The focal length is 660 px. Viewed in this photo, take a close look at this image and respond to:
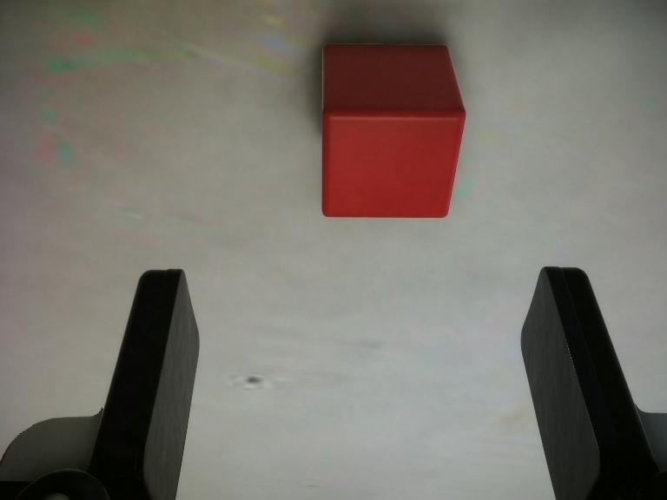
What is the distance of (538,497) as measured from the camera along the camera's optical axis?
32.0 centimetres

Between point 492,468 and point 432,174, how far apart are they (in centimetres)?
20.0

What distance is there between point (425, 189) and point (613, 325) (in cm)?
11.8

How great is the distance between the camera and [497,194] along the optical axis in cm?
18.6

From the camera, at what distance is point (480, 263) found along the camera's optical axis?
20.5 cm

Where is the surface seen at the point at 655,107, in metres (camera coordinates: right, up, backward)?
(0.081, 0.036, -0.166)

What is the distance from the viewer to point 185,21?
149 mm

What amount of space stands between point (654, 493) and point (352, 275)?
0.444 feet

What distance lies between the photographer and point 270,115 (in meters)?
0.167

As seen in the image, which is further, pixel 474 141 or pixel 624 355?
pixel 624 355

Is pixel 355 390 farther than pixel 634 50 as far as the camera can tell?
Yes

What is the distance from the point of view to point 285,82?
16.0 centimetres

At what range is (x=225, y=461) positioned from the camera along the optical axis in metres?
0.292

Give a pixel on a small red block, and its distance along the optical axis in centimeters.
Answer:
[365,156], 14.0 centimeters

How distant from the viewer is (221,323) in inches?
8.85

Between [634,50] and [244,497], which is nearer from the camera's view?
[634,50]

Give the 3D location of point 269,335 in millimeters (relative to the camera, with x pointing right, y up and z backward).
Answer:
(-22, -30, -230)

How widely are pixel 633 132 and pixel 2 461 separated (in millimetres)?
159
